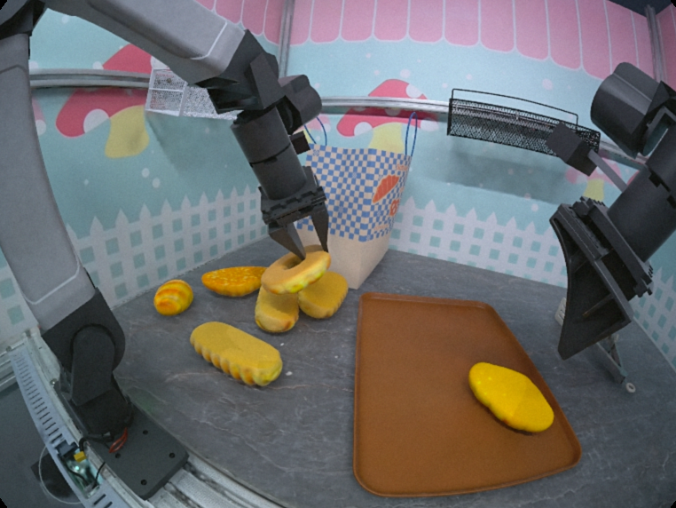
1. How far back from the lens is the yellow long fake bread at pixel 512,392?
26.0 centimetres
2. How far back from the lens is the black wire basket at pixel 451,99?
51.2 centimetres
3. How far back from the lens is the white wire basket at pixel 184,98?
37.9 centimetres
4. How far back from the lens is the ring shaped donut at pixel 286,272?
36.6 centimetres
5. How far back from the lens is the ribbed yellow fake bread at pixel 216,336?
32.8 centimetres
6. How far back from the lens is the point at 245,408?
27.3 centimetres
